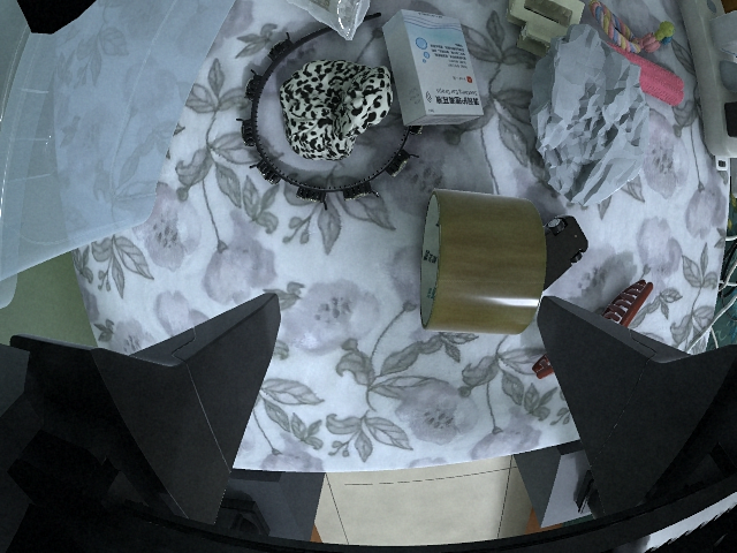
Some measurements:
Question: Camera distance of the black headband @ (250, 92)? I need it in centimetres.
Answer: I'd say 21.3 centimeters.

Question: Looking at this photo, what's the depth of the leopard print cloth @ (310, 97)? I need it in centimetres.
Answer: I'd say 20.2 centimeters.

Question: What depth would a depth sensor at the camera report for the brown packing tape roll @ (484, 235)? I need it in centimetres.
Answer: That's 16.8 centimeters.

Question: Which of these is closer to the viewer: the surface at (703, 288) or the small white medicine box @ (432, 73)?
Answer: The nearer one is the small white medicine box @ (432, 73).

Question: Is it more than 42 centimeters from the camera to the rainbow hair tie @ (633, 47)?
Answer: No

